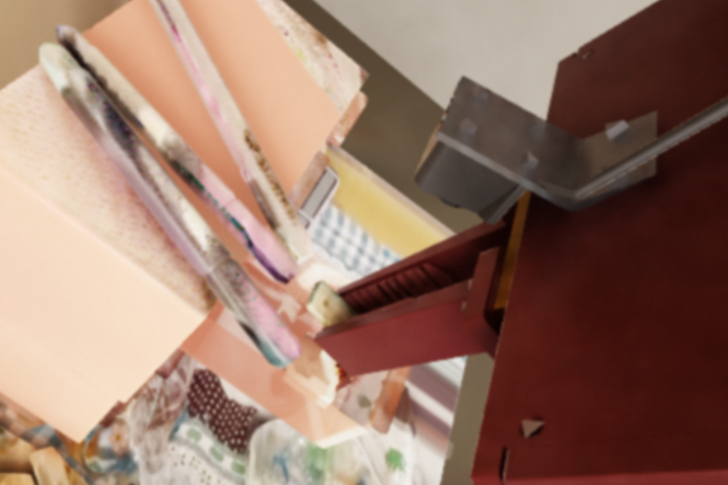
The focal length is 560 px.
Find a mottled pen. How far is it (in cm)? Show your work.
Location: (260, 321)
Opposite edges: (42, 43), (292, 362)
Apparent size = sqrt((292 - 42)**2 + (362 - 43)**2) = 405 px
Real size ~ 13.8 cm
Depth = focal length * real size / apparent size = 560 * 13.8 / 405 = 19.1 cm
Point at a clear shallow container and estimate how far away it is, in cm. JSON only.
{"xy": [344, 469], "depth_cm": 45.7}
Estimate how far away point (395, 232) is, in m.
0.614
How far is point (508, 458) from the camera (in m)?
0.094
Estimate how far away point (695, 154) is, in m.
0.113
